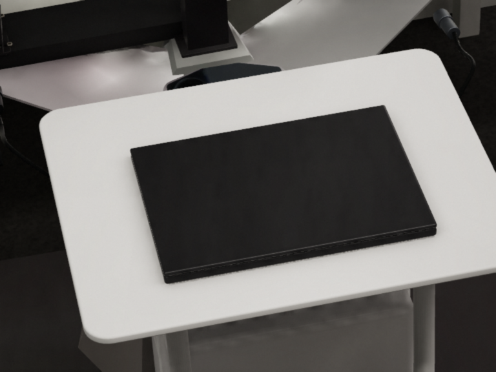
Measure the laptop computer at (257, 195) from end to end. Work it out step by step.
Real size ≈ 32.1 cm
Edges: (146, 216), (412, 168)
Size in the image = √((412 - 146)² + (216 - 168)²) = 270 px
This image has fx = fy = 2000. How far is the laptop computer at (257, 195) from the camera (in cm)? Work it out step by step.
Depth = focal length × real size / size in the image = 2000 × 32.1 / 270 = 237.8 cm
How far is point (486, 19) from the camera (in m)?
3.997
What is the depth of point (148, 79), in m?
2.688
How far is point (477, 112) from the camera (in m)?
3.776
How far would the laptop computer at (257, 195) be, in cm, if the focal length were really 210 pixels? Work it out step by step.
Depth = focal length × real size / size in the image = 210 × 32.1 / 270 = 25.0 cm
